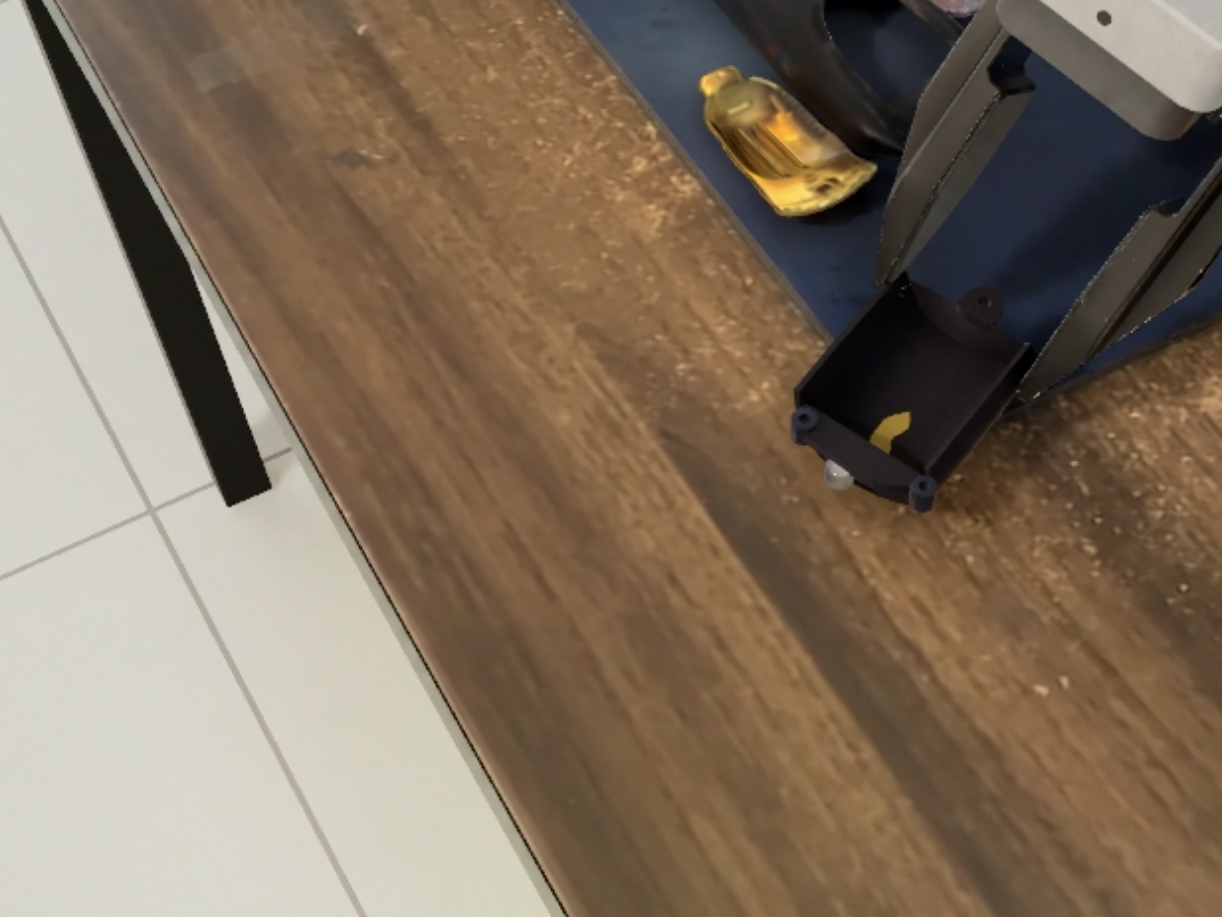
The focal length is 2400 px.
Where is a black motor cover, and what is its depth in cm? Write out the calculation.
Position in the image: (912, 371)
Endpoints: (840, 335), (982, 438)
Size in the image = √((982 - 840)² + (438 - 335)²) = 175 px
Actual size ≈ 3.8 cm
Distance from the camera = focal length × actual size / size in the image = 2400 × 3.8 / 175 = 52.1 cm
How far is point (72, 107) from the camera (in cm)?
129.6
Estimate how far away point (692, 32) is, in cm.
63.0
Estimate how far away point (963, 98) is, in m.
0.497
